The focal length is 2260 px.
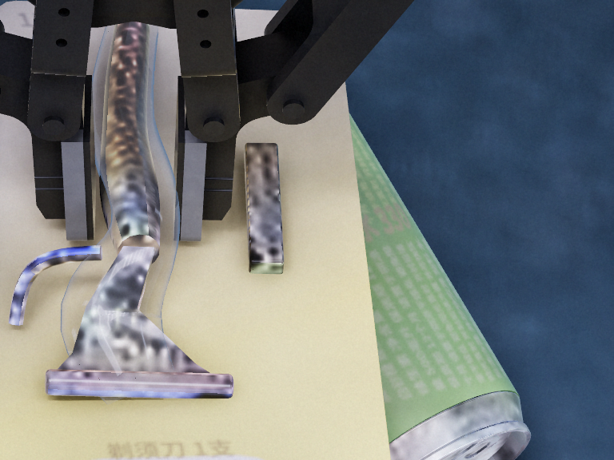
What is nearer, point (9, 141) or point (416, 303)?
point (9, 141)

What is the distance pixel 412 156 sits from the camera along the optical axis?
0.703 meters

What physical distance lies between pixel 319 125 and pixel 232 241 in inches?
1.88

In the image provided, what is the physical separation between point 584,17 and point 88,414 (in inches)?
10.97

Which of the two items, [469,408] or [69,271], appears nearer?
[69,271]

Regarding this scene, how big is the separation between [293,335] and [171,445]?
0.043 metres

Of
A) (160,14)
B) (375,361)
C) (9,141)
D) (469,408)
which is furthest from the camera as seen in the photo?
(469,408)

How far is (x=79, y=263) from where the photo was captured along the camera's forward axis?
545 millimetres

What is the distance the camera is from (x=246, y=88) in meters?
0.514

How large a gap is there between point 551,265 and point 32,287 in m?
0.205

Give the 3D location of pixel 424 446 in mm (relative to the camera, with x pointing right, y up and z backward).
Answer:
(31, -58, -605)

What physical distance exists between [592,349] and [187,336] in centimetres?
18.5

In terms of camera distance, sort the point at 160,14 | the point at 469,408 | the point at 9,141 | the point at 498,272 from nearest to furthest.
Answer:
the point at 160,14 < the point at 9,141 < the point at 469,408 < the point at 498,272

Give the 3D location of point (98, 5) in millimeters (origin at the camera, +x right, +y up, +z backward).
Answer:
(-45, 48, -487)

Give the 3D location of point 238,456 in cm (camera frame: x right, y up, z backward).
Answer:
(-1.5, -5.1, -51.0)

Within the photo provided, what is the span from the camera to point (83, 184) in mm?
529

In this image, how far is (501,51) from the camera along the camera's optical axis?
0.722 metres

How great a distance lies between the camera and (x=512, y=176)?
70.2cm

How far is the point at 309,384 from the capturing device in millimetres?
525

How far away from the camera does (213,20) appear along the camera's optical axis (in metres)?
0.484

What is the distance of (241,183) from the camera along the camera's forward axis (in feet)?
1.860

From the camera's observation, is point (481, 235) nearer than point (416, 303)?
No

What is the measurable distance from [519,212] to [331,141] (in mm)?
132
